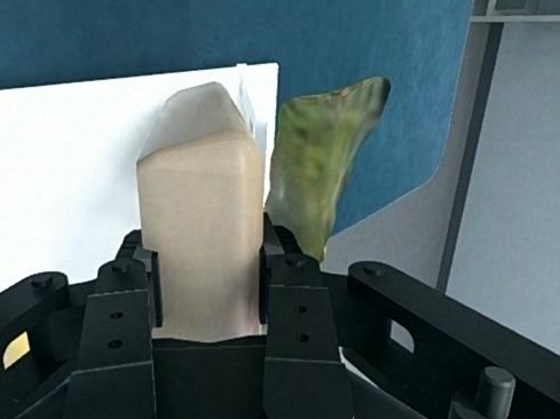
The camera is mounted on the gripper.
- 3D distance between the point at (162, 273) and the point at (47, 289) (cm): 3.3
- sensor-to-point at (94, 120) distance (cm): 21.2
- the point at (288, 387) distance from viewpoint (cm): 6.5
